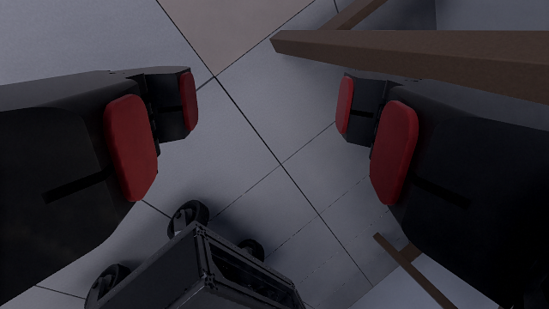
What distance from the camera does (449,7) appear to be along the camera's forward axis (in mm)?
784

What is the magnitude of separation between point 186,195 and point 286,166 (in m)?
0.38

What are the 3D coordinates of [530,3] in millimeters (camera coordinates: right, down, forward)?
(698, -411, 613)

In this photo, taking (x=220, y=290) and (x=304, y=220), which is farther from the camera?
(x=304, y=220)

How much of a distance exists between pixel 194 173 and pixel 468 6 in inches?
41.46

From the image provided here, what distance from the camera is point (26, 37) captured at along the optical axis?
18.01 inches

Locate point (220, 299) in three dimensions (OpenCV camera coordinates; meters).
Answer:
(-0.102, 0.276, 0.427)

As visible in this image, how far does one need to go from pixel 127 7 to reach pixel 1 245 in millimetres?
625

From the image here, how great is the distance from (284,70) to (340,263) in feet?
4.07

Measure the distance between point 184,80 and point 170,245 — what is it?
51.9 cm

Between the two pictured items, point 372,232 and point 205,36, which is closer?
point 205,36

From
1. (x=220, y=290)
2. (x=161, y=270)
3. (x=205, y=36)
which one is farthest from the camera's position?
(x=205, y=36)

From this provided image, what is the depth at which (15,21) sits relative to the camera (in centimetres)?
44.2

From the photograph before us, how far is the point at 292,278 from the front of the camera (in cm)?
127.5

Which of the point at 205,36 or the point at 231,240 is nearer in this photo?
the point at 205,36

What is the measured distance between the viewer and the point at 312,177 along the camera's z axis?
0.97 m

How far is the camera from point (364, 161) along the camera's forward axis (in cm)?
105.9

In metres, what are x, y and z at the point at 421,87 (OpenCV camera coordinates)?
(0.056, -0.025, 0.085)

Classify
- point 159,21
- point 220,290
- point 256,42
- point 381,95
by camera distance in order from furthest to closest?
point 256,42
point 159,21
point 220,290
point 381,95

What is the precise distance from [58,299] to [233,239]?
600 millimetres

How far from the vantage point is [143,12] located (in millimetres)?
511

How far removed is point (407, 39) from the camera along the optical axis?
0.956ft

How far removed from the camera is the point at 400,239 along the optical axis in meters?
1.60
